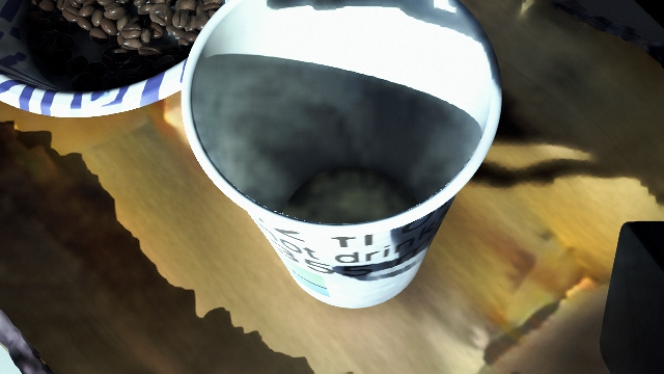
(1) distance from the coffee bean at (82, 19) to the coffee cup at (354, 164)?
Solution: 0.15 m
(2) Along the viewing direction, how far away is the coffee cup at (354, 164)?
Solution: 0.31 m
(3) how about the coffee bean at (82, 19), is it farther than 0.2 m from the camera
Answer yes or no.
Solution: Yes
